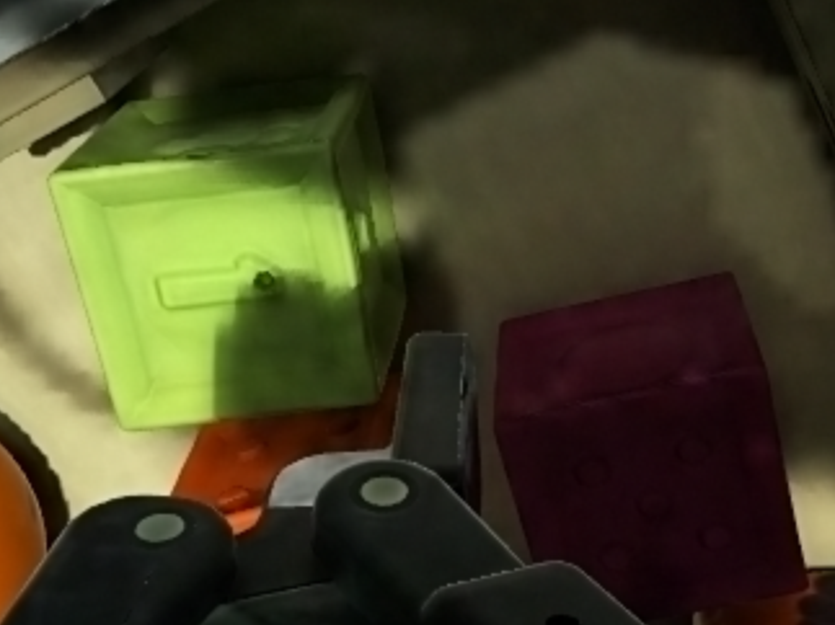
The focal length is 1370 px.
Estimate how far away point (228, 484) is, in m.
0.30
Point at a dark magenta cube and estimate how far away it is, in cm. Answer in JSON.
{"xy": [598, 388], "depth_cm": 27.9}
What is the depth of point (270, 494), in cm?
13.1
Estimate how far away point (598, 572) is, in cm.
28.8
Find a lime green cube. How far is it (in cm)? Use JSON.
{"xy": [192, 251], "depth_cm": 26.1}
